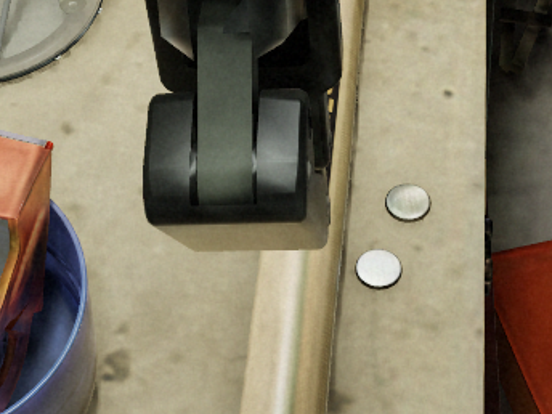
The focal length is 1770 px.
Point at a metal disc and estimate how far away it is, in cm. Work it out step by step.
Pixel: (374, 262)
Endpoints: (362, 253), (394, 285)
Apparent span = √((394 − 362)² + (285 − 253)²) = 45 px
Physical span ≈ 1.6 cm
Distance from the camera = focal length × physical span ÷ apparent span = 1770 × 1.6 ÷ 45 = 62.9 cm
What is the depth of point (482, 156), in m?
0.626
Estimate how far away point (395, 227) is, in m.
0.610
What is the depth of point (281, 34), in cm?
29.2
